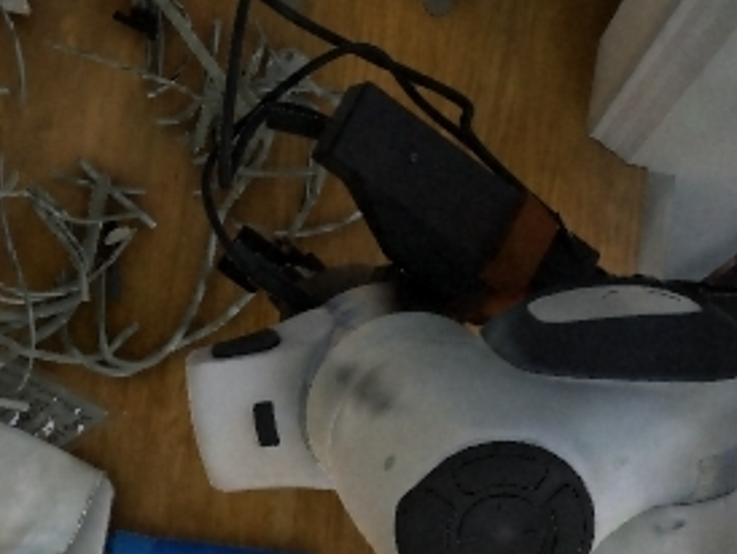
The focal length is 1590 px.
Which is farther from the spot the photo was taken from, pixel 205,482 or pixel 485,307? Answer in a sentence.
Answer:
Comparing pixel 485,307 and pixel 205,482, the more distant object is pixel 205,482.
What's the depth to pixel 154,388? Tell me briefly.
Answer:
Judging by eye, pixel 154,388 is 36.4 in from the camera.
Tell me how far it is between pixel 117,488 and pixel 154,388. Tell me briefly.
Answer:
The distance of pixel 117,488 from pixel 154,388 is about 2.4 in.
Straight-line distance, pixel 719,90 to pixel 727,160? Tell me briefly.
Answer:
The distance of pixel 719,90 from pixel 727,160 is about 4.6 in.
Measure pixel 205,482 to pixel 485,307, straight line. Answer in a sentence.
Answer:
A string stretched from pixel 205,482 to pixel 485,307 would measure 10.2 in.
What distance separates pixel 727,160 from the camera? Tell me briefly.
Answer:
The scene depth at pixel 727,160 is 36.9 in.
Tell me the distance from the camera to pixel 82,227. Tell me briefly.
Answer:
The camera is separated from pixel 82,227 by 37.1 in.
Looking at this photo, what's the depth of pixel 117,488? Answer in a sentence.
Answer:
The distance from the camera to pixel 117,488 comes out to 35.8 in.
